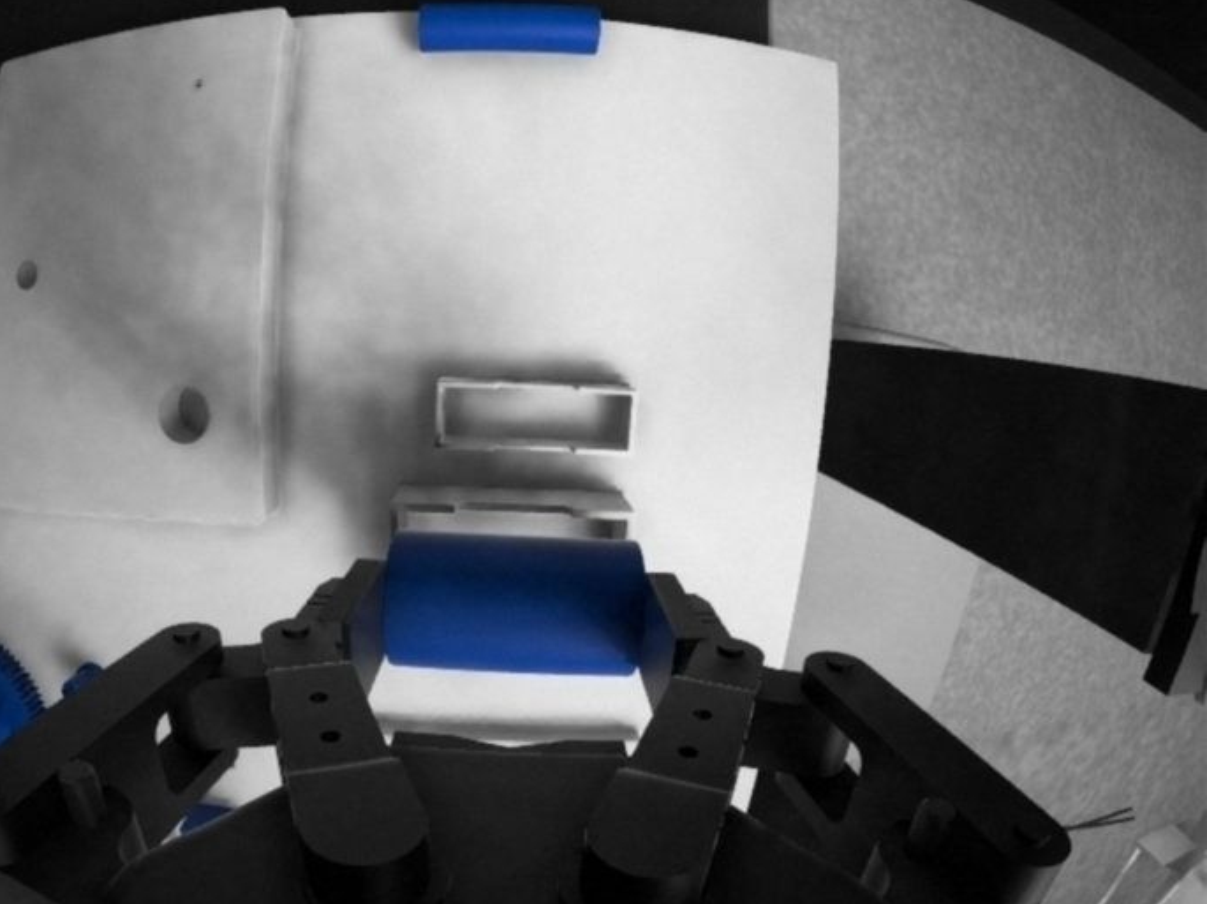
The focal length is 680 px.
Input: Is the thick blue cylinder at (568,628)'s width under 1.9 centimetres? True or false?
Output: false
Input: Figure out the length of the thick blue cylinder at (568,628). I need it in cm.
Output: 5.8 centimetres
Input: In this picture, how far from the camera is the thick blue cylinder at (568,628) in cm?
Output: 14.5 centimetres
